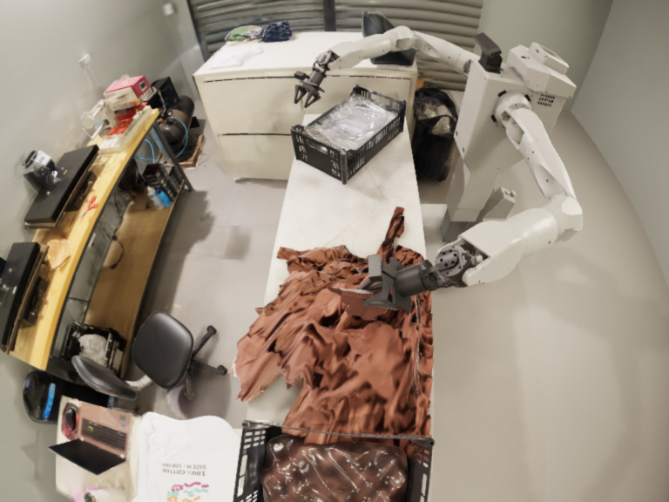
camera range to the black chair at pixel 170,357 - 138 cm
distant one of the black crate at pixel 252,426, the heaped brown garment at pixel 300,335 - The heaped brown garment
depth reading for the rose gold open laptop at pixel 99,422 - 97 cm
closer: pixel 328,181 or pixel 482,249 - Pixel 482,249
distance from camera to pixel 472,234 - 54 cm
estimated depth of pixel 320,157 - 119 cm
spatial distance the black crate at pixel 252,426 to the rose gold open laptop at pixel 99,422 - 109 cm
